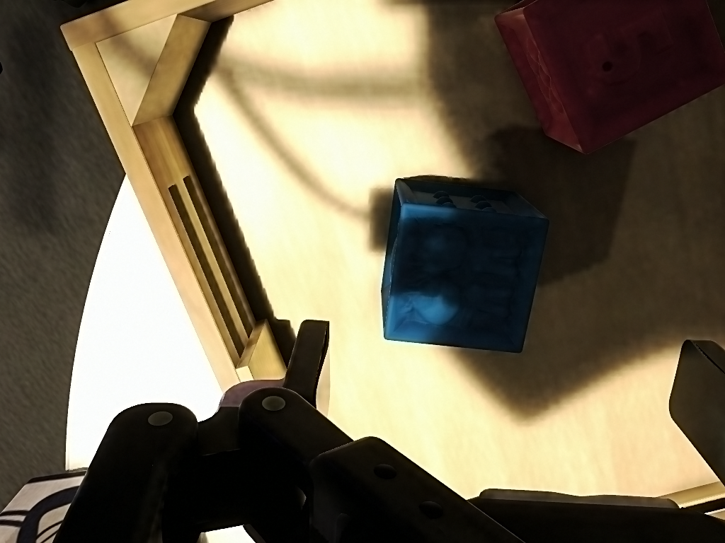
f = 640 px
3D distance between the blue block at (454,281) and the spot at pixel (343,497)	0.159 metres
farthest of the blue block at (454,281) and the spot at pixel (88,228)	the spot at pixel (88,228)
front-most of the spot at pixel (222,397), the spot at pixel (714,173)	the spot at pixel (222,397)
